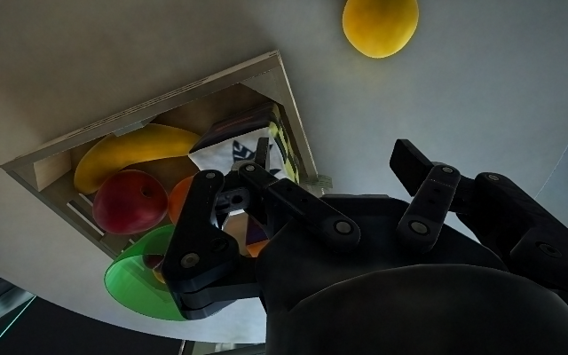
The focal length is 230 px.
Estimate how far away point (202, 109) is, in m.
0.253
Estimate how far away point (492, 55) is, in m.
0.234
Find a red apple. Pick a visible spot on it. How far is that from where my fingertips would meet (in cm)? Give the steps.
Where the fingertips would meet: pixel (327, 141), depth ≈ 17.1 cm
Red apple: pixel (135, 192), depth ≈ 25.2 cm
Ahead = object depth - fingertip depth = 25.2 - 17.1 = 8.1 cm
Right of the fingertips ≈ -19.5 cm
Down from the fingertips ≈ 4.2 cm
Distance = √(ahead² + right² + down²) = √(8.1² + (-19.5)² + 4.2²) = 21.5 cm
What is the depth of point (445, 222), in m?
0.366
